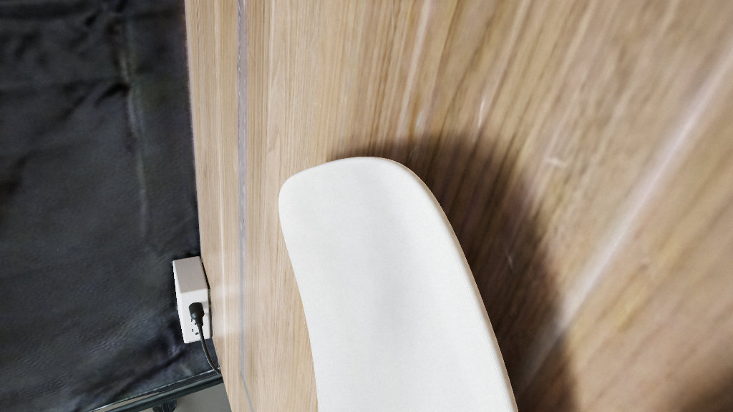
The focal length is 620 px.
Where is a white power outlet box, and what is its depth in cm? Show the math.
Location: (190, 318)
Endpoints: (179, 318), (212, 314)
Size in pixels = √((212 - 179)² + (318 - 314)²) = 33 px
Real size ≈ 5.2 cm
Distance from the camera = focal length · real size / size in pixels = 620 · 5.2 / 33 = 97.7 cm
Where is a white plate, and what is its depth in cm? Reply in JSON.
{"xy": [413, 332], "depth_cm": 25.7}
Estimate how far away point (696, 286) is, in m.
0.131
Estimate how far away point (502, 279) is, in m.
0.200
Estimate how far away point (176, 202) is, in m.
0.936
